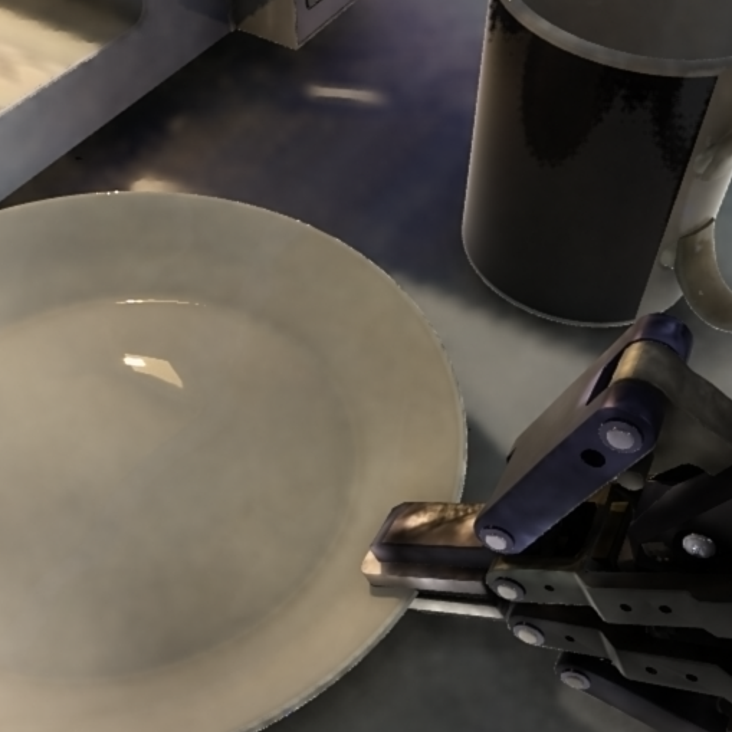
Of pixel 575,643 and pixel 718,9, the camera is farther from pixel 718,9.
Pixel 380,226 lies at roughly 36.8 centimetres from the camera.
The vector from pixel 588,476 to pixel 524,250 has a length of 15.8 centimetres.
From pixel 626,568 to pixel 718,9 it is 20.8 centimetres.
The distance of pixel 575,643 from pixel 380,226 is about 19.7 centimetres.
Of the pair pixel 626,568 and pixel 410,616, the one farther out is pixel 410,616.
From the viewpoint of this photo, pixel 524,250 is 31.9 centimetres away.
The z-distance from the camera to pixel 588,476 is 17.2 centimetres.
